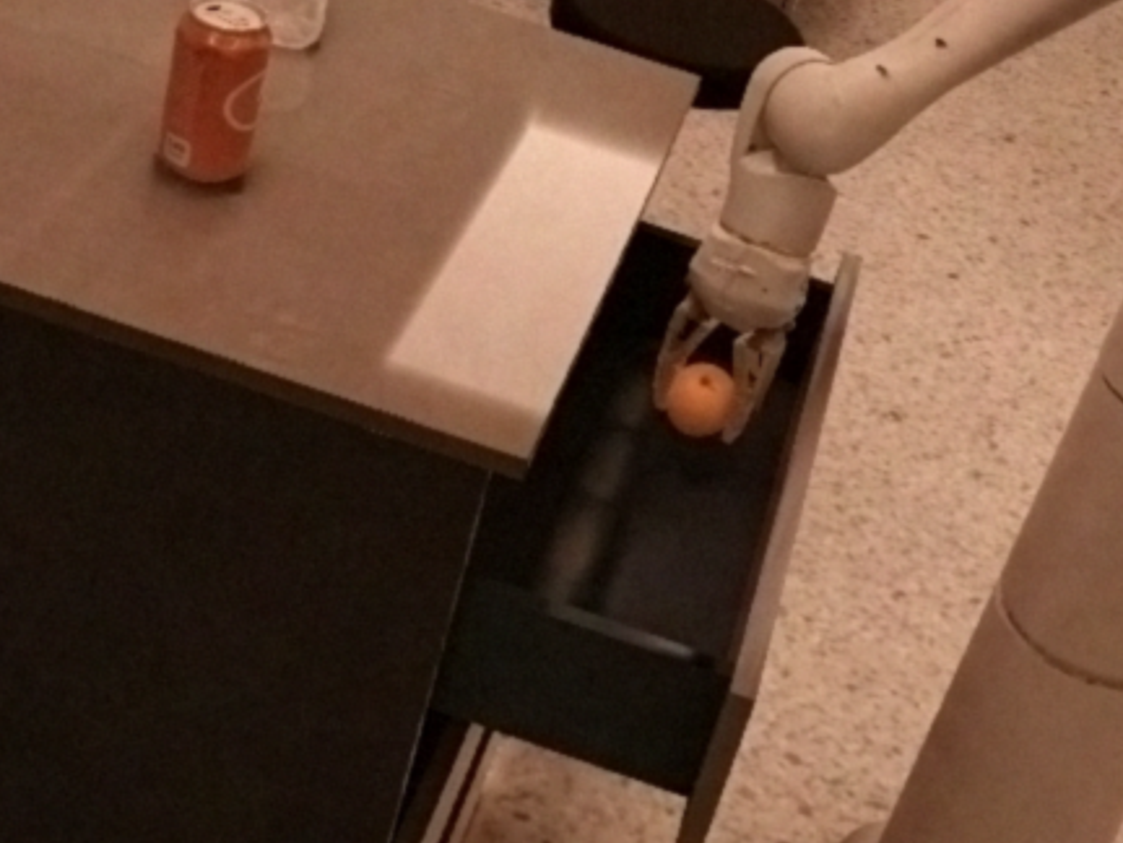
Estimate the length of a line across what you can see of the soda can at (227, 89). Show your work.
True size ~ 6.6 cm
Endpoints: (166, 79), (262, 95)
Size in pixels = sqrt((262 - 166)**2 + (95 - 79)**2) = 97 px
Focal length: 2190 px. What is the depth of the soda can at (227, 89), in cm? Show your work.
Distance from the camera = focal length * true size / size in pixels = 2190 * 6.6 / 97 = 149.0 cm
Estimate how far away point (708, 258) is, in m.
1.720
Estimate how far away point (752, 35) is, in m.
2.830
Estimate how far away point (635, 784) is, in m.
2.329
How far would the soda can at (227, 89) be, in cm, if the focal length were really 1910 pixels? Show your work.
Distance from the camera = focal length * true size / size in pixels = 1910 * 6.6 / 97 = 130.0 cm
